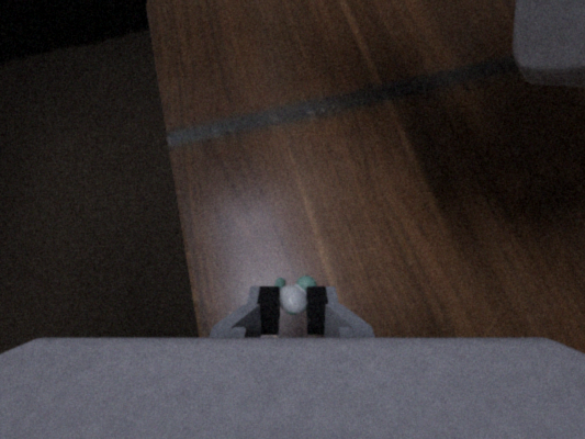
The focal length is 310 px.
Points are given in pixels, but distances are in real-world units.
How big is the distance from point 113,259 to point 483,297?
4.050 ft

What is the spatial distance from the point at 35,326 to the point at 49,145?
74.4cm

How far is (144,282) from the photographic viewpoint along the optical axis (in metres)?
1.14

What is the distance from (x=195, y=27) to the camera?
34.8 centimetres

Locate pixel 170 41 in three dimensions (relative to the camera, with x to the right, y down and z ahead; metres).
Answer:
(-0.133, -0.195, 0.342)

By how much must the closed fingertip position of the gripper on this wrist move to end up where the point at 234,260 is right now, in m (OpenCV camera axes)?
(-0.049, -0.006, 0.096)

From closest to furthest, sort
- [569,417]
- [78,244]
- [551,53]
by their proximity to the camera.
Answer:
[569,417]
[551,53]
[78,244]

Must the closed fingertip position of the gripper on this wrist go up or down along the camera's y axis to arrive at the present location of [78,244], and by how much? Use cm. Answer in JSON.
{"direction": "down", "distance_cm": 5.4}

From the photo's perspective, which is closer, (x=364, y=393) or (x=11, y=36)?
(x=364, y=393)

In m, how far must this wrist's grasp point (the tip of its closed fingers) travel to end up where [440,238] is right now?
0.16

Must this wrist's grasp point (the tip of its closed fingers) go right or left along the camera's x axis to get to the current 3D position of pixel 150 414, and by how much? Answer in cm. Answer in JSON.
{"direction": "left", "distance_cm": 3.8}

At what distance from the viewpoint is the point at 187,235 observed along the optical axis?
26.8 cm

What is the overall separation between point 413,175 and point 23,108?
1792mm

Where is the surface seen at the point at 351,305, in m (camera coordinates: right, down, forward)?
(0.047, 0.068, 0.245)

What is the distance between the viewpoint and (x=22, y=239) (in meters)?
1.20

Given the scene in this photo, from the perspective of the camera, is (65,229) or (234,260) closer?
(234,260)

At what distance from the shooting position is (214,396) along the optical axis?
0.09 meters

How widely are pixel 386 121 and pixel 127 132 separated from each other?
134.9cm

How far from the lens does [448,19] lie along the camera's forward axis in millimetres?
344

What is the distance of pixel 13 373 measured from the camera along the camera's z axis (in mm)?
97

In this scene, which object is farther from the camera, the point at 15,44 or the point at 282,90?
the point at 15,44

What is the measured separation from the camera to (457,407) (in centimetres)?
8.4

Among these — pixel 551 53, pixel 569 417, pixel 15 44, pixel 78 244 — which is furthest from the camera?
pixel 15 44

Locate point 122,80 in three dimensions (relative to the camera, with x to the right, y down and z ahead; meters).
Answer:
(-0.782, -0.641, 1.445)

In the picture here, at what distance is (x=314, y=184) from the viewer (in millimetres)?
281

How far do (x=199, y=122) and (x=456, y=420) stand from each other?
301 mm

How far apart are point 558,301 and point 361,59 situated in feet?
0.93
